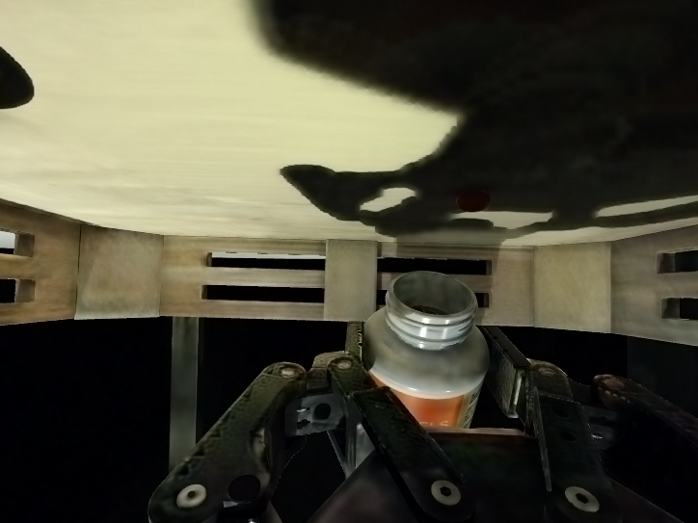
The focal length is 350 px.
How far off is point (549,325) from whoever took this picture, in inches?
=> About 8.2 in.
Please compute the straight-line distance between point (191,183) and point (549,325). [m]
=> Around 0.203 m, point to point.
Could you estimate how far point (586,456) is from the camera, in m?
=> It's about 0.075 m away.
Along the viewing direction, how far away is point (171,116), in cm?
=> It's roughly 6.7 cm from the lens.
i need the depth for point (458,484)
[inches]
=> It's about 2.6 in away.
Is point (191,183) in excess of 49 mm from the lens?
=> Yes.
